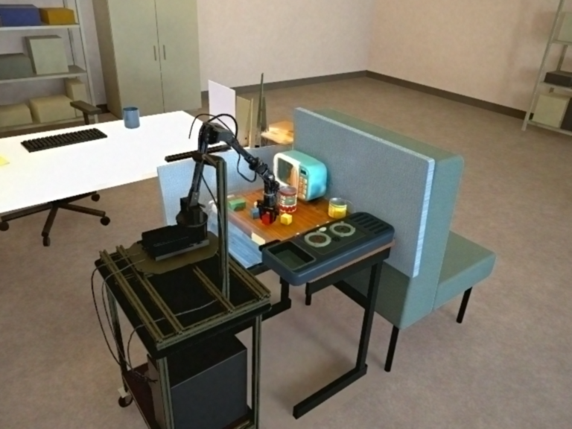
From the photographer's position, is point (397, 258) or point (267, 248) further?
point (397, 258)

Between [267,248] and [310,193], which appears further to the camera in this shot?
[310,193]

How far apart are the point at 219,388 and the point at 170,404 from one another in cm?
19.3

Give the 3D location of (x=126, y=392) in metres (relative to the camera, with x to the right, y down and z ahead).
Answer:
(-0.600, 0.670, 1.728)

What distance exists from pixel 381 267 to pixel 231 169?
767 millimetres

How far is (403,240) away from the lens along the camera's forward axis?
1.59 meters

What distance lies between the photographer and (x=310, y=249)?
144.1 centimetres

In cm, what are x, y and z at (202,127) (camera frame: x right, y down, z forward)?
(-24.1, -25.2, 133.3)

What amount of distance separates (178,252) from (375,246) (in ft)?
2.08

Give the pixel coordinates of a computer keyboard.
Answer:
(80,136)

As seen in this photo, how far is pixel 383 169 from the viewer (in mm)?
1576

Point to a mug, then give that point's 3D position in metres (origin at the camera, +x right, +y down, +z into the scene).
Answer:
[129, 112], at (-0.802, -0.526, 2.363)

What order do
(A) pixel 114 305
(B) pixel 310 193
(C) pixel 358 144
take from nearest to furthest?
(A) pixel 114 305 < (C) pixel 358 144 < (B) pixel 310 193

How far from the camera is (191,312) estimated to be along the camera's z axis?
1.27 m

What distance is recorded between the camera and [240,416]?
154.2 centimetres

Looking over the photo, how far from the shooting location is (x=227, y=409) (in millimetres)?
1478

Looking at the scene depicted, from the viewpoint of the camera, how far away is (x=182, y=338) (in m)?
1.17

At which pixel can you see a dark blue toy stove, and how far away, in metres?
(290, 255), 1.468 metres

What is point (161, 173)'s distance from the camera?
180.7 centimetres

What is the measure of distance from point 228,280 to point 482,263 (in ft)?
4.11
